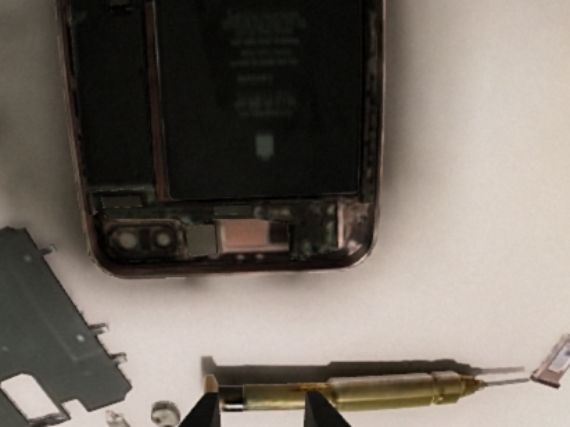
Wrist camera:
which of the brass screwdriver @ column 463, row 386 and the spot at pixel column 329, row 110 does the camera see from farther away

brass screwdriver @ column 463, row 386

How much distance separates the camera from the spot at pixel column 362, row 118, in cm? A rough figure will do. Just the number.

13

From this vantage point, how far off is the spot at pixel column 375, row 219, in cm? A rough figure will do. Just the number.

13

